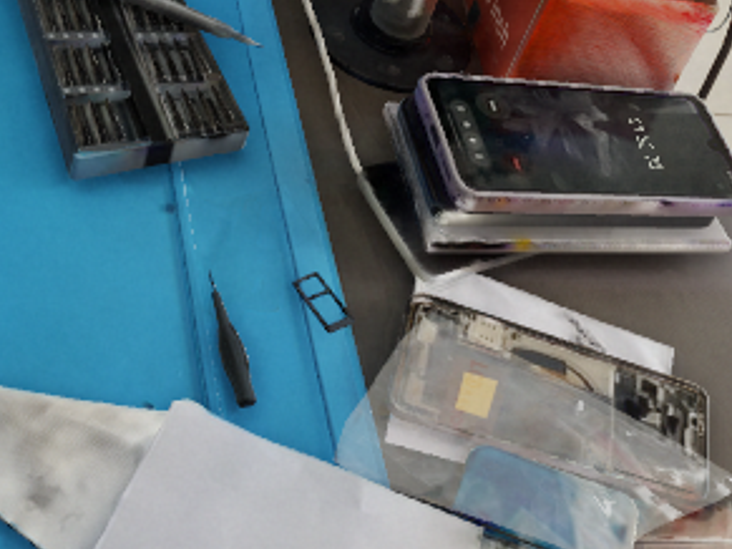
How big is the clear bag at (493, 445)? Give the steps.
Actual size ~ 12.8 cm
Edges: (373, 382), (652, 528)
Apparent size = sqrt((652 - 373)**2 + (528 - 382)**2) = 315 px
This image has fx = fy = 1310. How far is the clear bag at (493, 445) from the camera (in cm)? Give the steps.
Depth = focal length * actual size / apparent size = 1310 * 12.8 / 315 = 53.2 cm
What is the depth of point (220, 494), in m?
0.488
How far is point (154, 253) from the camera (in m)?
0.566
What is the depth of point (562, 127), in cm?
65.0
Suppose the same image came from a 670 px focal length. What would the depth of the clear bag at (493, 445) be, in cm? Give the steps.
Depth = focal length * actual size / apparent size = 670 * 12.8 / 315 = 27.2 cm
